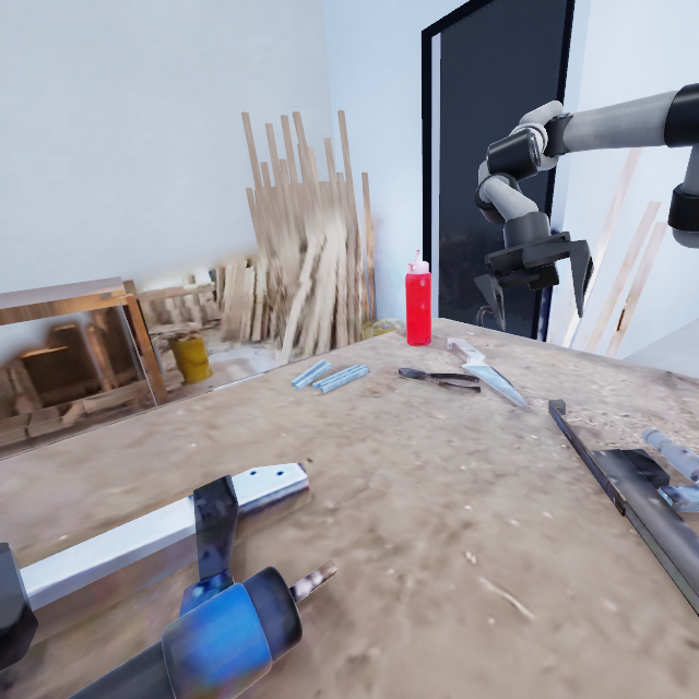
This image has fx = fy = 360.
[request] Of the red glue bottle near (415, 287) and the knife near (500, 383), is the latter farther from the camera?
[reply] No
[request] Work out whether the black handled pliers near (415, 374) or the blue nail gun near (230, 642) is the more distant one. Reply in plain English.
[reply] Measured from the camera, the farther of the black handled pliers near (415, 374) and the blue nail gun near (230, 642) is the black handled pliers.
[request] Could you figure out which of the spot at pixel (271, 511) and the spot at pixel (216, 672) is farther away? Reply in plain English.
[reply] Comparing the spot at pixel (271, 511) with the spot at pixel (216, 672), the object at greater depth is the spot at pixel (271, 511).
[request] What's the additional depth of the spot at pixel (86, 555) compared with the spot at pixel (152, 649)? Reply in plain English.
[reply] How much farther the spot at pixel (86, 555) is than the spot at pixel (152, 649) from the camera: 9.8 centimetres.
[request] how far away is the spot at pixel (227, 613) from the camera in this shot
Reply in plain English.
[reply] The spot at pixel (227, 613) appears at a camera distance of 24.4 centimetres.
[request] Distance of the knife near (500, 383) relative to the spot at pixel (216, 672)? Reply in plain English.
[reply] The distance from the spot at pixel (216, 672) to the knife near (500, 383) is 54.1 centimetres.
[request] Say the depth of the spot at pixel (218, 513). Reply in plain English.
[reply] Looking through the camera, the spot at pixel (218, 513) is about 35.8 centimetres away.
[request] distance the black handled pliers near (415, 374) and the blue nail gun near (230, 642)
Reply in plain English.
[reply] Measured in 3D, the distance from the black handled pliers near (415, 374) to the blue nail gun near (230, 642) is 50.6 centimetres.
